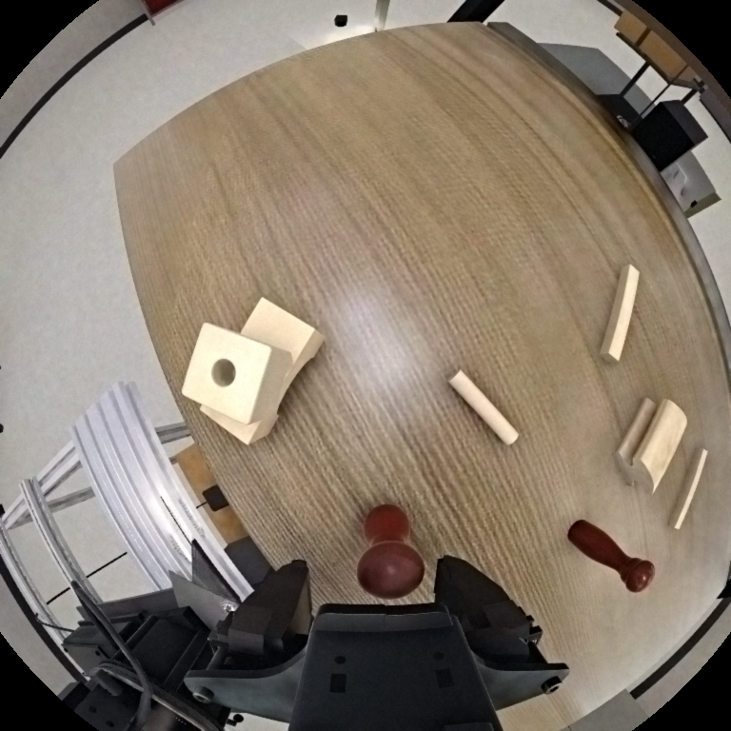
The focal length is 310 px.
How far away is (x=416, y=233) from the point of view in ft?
0.529

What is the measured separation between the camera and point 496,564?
152mm

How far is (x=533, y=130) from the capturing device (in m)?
0.163

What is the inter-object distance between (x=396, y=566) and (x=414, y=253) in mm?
150

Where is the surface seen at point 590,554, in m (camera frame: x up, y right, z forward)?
(-0.109, 0.129, 0.123)

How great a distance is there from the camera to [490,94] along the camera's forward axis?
0.544 feet

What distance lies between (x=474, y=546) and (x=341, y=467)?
9.2 centimetres

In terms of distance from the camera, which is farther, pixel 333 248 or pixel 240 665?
pixel 333 248

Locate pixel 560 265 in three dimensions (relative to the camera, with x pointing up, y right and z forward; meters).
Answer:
(0.062, 0.119, 0.159)

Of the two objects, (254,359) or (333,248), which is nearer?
(254,359)

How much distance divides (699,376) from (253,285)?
34.4 centimetres

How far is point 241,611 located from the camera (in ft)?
0.217

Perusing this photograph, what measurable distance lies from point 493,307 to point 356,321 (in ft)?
0.246

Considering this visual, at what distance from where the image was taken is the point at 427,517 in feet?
0.507

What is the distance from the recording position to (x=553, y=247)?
0.522ft

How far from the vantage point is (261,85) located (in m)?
0.171

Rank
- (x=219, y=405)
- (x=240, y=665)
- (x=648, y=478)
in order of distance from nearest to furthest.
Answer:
(x=240, y=665)
(x=219, y=405)
(x=648, y=478)
